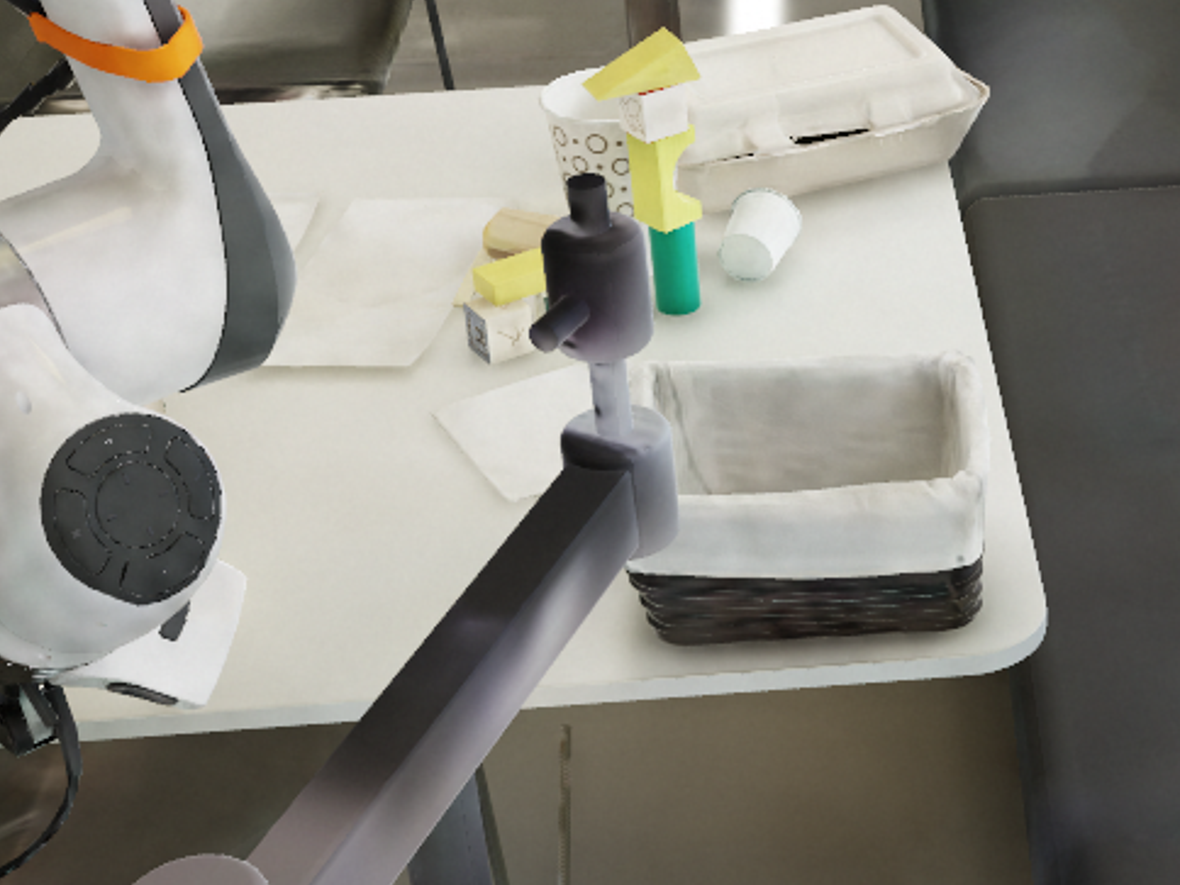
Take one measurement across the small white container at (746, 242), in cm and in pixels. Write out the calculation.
Physical size ≈ 6.1 cm
Edge pixels: (725, 270), (784, 196)
Size in pixels = sqrt((784 - 725)^2 + (270 - 196)^2) = 95 px
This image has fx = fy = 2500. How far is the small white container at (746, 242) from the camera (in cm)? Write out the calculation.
Depth = focal length * physical size / size in pixels = 2500 * 6.1 / 95 = 160.5 cm
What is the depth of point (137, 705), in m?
1.22
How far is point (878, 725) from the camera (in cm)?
240.3
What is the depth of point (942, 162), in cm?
172.5
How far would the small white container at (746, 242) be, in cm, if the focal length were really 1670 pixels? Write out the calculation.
Depth = focal length * physical size / size in pixels = 1670 * 6.1 / 95 = 107.2 cm
